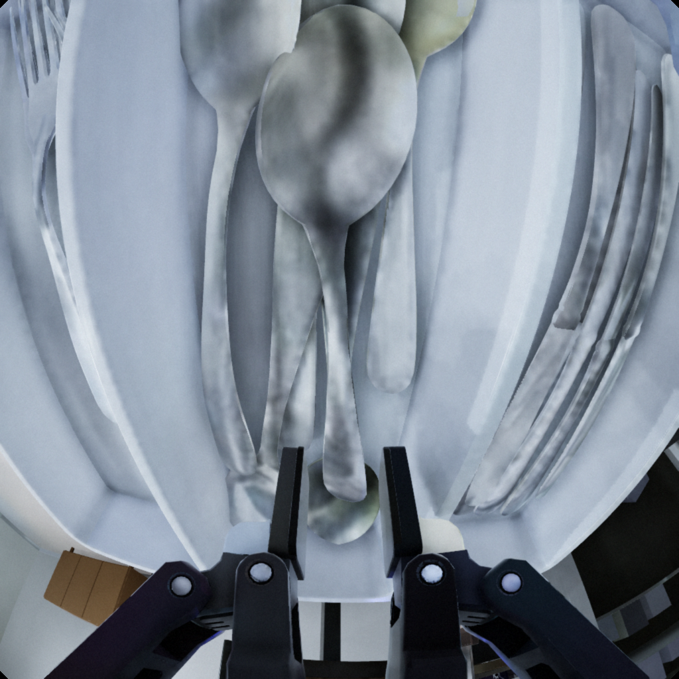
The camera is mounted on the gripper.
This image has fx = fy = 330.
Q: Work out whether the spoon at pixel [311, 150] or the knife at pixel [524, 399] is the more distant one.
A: knife
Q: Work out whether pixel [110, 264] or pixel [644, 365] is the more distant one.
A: pixel [644, 365]
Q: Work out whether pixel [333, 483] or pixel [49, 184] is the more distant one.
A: pixel [333, 483]
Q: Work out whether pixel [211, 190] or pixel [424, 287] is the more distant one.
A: pixel [424, 287]
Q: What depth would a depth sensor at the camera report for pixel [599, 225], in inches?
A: 2.9
